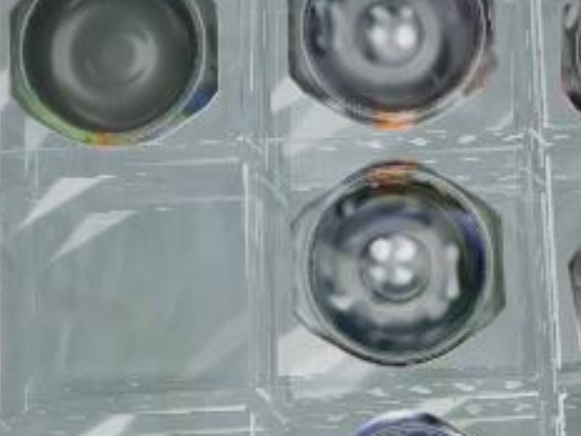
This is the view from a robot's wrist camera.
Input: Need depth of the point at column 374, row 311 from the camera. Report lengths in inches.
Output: 11.8 inches
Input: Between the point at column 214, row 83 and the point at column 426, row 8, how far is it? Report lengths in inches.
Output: 2.3 inches
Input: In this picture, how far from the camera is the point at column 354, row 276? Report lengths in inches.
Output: 11.9 inches
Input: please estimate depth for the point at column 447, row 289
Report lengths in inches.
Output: 11.8 inches
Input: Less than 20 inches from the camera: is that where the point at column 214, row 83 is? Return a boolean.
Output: true
